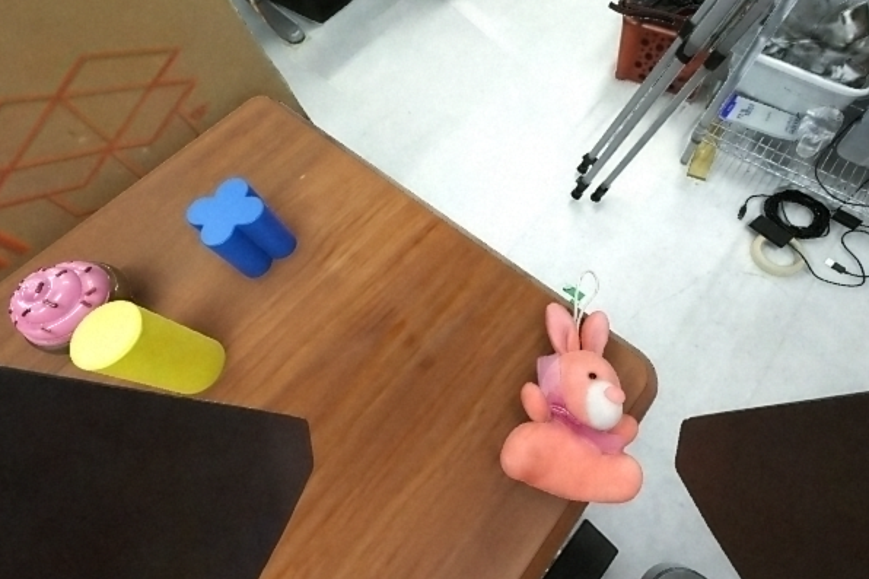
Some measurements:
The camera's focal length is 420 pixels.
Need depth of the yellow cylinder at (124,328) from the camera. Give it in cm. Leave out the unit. 17.8
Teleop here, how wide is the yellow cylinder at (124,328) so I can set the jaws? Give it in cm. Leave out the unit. 3.2
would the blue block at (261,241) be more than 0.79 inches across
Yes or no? yes
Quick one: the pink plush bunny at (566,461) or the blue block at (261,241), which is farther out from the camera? blue block
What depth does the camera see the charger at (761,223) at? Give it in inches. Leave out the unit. 40.4
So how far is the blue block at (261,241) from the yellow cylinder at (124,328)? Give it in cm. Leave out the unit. 7.6
